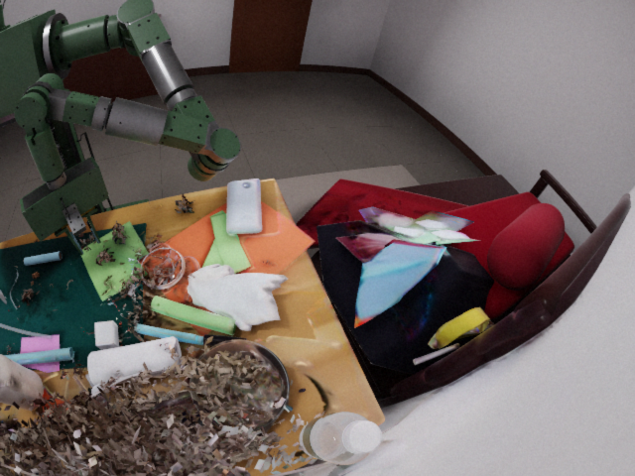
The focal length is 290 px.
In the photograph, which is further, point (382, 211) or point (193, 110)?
point (382, 211)

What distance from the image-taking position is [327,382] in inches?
16.70

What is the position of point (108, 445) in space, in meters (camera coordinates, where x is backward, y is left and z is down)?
(-0.226, 0.257, 0.255)

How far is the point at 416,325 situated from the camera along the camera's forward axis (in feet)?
2.211

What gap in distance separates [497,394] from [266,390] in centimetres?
30.8

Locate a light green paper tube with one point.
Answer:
(177, 312)

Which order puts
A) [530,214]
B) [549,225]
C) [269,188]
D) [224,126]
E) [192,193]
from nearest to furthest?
[192,193] → [269,188] → [549,225] → [530,214] → [224,126]

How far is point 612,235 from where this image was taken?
0.465 metres

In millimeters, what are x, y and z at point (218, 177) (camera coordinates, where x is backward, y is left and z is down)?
(-1761, 631, -390)

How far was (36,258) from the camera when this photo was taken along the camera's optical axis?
40.4cm

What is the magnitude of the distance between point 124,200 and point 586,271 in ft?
6.639

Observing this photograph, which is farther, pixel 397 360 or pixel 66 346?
pixel 397 360

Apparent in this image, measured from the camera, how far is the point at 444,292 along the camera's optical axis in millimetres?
758

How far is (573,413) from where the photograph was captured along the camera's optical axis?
0.090 m

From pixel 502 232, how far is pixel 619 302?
924 mm

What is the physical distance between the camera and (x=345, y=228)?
836 millimetres

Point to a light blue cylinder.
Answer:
[181, 336]

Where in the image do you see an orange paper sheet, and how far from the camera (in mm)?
[274, 246], 572 mm

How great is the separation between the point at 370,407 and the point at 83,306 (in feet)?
1.738

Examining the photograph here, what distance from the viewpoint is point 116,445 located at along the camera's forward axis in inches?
7.55
